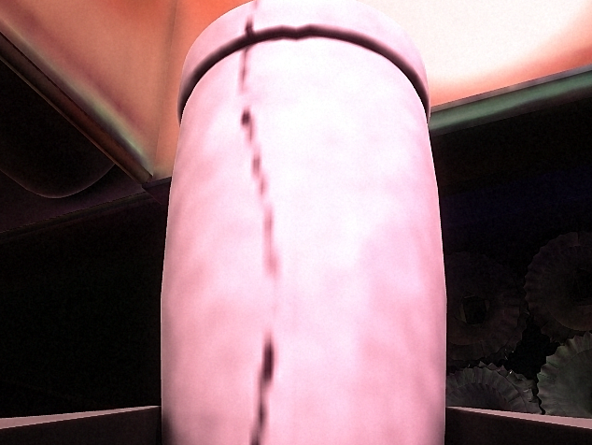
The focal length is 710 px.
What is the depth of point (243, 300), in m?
0.10
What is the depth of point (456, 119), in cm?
19.5
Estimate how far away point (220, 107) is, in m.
0.12
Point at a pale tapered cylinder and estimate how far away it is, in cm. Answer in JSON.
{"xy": [338, 388], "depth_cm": 8.8}
